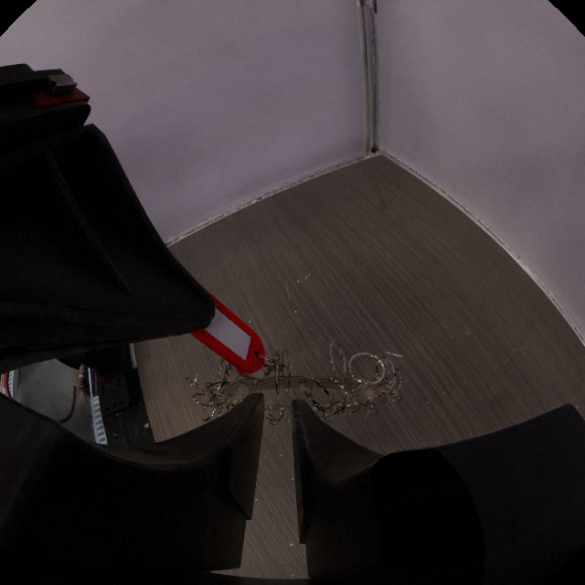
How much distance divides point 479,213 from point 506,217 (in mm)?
75

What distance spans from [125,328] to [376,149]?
80.3cm

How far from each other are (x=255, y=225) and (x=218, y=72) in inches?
13.23

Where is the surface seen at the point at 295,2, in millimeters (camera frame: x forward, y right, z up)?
(311, 6, 588)

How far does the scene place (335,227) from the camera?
491mm

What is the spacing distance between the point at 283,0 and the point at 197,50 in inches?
8.14

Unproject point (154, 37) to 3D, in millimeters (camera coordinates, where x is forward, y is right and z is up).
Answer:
(276, -246, 456)

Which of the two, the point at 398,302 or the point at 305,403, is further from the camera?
the point at 398,302

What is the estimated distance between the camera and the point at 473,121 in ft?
1.16

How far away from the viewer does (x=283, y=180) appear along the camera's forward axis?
0.67 m

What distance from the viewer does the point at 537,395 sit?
26.0 centimetres

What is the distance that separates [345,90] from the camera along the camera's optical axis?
0.53 metres

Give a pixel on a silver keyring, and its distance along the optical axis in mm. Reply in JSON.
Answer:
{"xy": [227, 396], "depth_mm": 183}

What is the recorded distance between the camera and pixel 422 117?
467 mm

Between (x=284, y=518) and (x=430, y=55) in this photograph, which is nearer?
(x=284, y=518)

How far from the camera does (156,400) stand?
0.36m

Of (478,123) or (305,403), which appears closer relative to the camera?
(305,403)

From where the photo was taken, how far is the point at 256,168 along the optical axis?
60.7 cm
